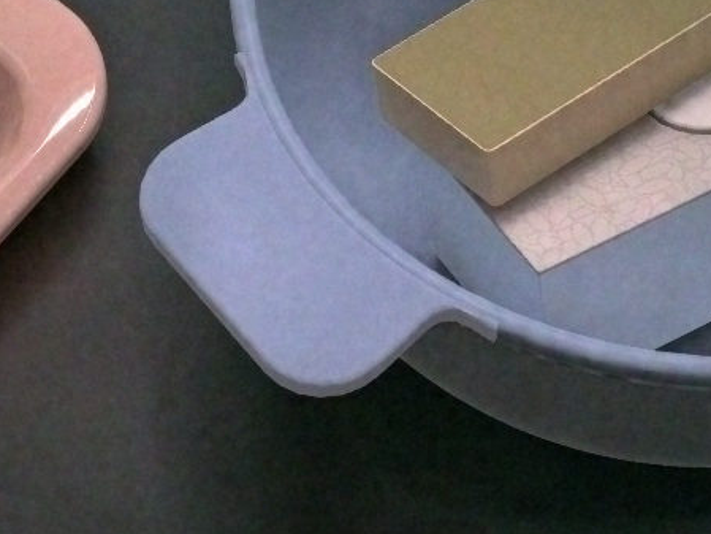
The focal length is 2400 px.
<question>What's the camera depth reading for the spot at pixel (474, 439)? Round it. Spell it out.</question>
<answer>Thirty-two centimetres</answer>
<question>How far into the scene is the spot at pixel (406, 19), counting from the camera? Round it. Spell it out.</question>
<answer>Thirty-four centimetres</answer>
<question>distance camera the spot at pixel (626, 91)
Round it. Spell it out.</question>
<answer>Thirty centimetres</answer>
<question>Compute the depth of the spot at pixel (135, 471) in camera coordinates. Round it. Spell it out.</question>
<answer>Thirty-two centimetres</answer>
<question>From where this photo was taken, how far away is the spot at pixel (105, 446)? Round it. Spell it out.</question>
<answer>Thirty-two centimetres</answer>
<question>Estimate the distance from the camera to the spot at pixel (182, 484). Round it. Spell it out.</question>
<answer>Thirty-two centimetres</answer>
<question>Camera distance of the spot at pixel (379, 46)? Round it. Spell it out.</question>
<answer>Thirty-four centimetres</answer>
